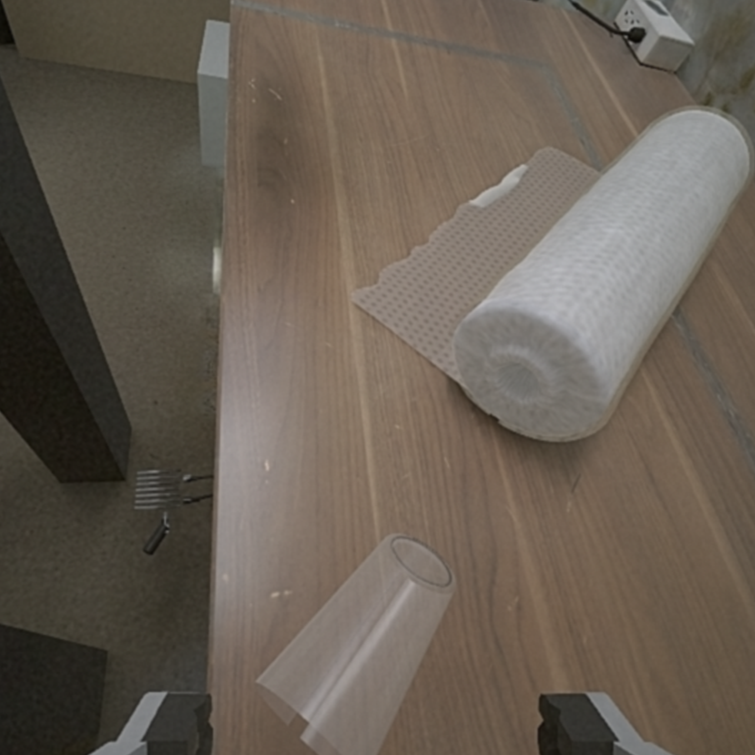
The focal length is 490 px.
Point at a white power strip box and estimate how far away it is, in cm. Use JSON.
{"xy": [655, 45], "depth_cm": 79.5}
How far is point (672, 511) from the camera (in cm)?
40.1
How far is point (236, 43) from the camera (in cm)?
59.7
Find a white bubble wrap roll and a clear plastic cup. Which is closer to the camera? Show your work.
White bubble wrap roll: pixel (575, 289), depth ≈ 32.5 cm
Clear plastic cup: pixel (391, 595), depth ≈ 26.6 cm
Compare the depths: 26.6 < 32.5
Answer: clear plastic cup
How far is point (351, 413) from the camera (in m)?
0.381
